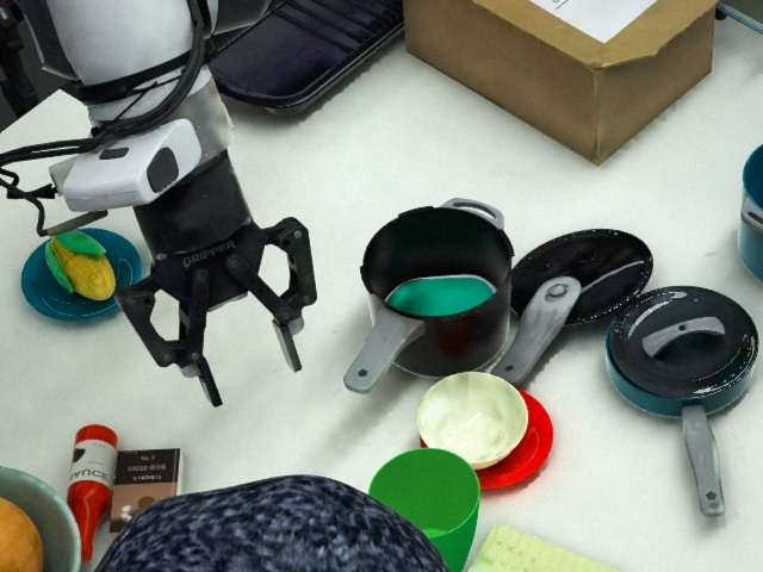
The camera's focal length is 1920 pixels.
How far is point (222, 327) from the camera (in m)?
1.545
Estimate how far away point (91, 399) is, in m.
1.504
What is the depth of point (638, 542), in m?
1.374
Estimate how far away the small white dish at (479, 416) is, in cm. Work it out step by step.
True size ≈ 7.9 cm
Edges: (424, 394), (520, 439)
Apparent size = sqrt((520 - 424)^2 + (439 - 394)^2) = 106 px
Distance from the camera = focal length * true size / apparent size = 1920 * 7.9 / 106 = 143.1 cm
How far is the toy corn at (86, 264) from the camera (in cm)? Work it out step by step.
True size ≈ 4.5 cm
Edges: (54, 276), (105, 258)
Apparent size = sqrt((105 - 54)^2 + (276 - 258)^2) = 54 px
Distance from the camera = focal length * true size / apparent size = 1920 * 4.5 / 54 = 160.0 cm
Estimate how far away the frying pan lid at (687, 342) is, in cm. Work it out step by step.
True size ≈ 11.1 cm
Edges: (610, 342), (759, 342)
Apparent size = 759 - 610 = 149 px
Distance from the camera = focal length * true size / apparent size = 1920 * 11.1 / 149 = 143.0 cm
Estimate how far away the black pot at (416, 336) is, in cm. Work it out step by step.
True size ≈ 14.3 cm
Edges: (422, 376), (449, 199)
Apparent size = sqrt((449 - 422)^2 + (376 - 199)^2) = 179 px
Distance from the camera = focal length * true size / apparent size = 1920 * 14.3 / 179 = 153.4 cm
